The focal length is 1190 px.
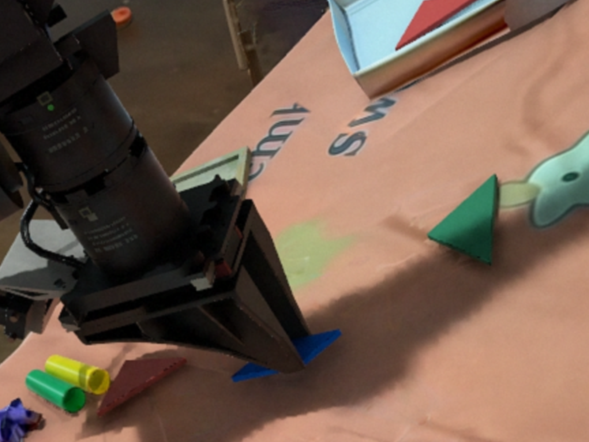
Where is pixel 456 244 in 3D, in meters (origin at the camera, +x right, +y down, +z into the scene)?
(0.093, 0.014, 0.687)

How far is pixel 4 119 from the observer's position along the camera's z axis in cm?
55.7

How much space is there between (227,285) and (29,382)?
0.730 ft

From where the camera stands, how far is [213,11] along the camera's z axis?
8.127 feet

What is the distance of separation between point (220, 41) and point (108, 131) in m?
1.79

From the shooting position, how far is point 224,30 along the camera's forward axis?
2.36 meters

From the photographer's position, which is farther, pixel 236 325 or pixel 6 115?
pixel 236 325

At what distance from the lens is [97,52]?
1.877 feet

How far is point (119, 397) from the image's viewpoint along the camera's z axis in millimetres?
708

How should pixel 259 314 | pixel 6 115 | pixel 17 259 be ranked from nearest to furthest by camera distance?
pixel 6 115
pixel 259 314
pixel 17 259

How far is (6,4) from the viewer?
508mm

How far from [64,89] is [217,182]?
114 millimetres

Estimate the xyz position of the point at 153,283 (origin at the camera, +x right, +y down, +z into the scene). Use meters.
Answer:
(-0.071, 0.031, 0.591)

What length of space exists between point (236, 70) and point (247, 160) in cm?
133.6

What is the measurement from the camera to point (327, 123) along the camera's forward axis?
86.4cm

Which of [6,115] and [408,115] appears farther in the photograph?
[408,115]

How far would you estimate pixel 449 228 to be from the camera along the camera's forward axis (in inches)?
27.66
